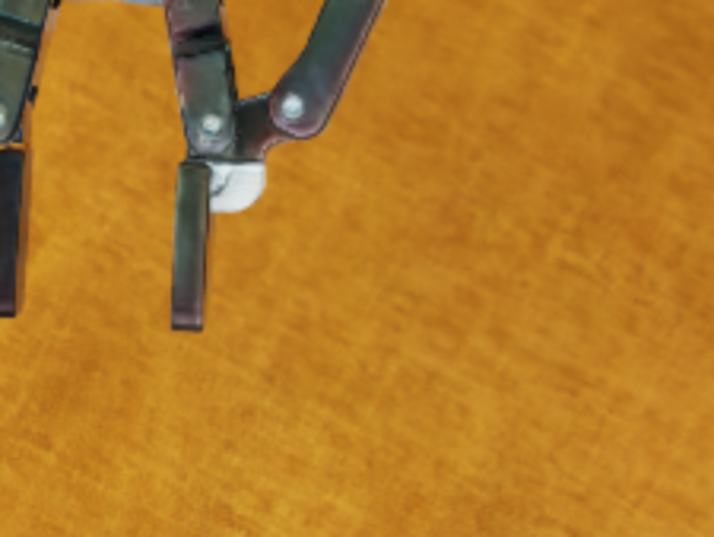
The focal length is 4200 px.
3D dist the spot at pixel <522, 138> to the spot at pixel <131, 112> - 10.7 centimeters.
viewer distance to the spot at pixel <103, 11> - 116.3 centimeters.
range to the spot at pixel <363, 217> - 113.6 centimeters.
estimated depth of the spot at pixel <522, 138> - 114.3 centimeters.
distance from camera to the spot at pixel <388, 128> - 114.6 centimeters.
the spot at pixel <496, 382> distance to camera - 111.6 centimeters.
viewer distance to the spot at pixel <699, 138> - 114.2 centimeters.
